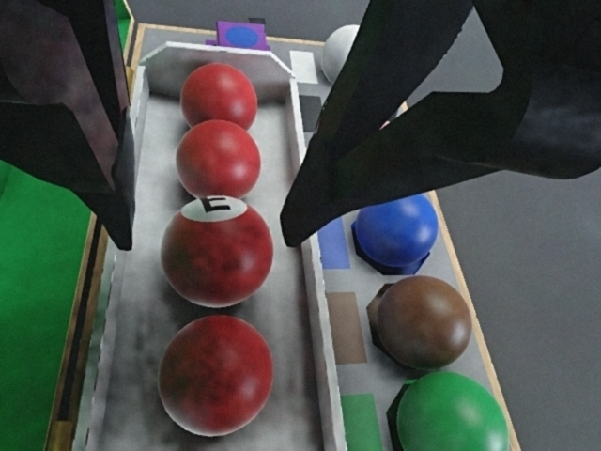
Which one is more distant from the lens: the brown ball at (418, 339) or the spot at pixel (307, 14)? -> the spot at pixel (307, 14)
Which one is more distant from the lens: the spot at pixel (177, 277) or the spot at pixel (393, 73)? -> the spot at pixel (177, 277)
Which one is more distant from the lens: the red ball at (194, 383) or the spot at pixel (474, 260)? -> the spot at pixel (474, 260)
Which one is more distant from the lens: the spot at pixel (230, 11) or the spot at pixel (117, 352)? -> the spot at pixel (230, 11)
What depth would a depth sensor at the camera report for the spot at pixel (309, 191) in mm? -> 99 mm
